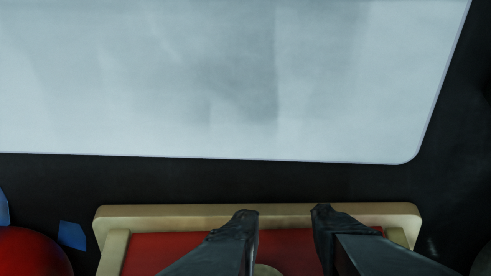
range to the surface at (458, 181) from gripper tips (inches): 3.9
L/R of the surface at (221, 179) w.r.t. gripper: left
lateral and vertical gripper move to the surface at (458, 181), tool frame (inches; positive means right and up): +3.2, -0.7
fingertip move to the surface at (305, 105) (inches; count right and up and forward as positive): +0.4, +0.9, +1.5
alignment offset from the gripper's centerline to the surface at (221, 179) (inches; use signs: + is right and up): -0.9, -0.7
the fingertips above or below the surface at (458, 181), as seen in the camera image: below
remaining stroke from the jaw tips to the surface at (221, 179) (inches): 2.0
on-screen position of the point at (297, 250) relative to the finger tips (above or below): below
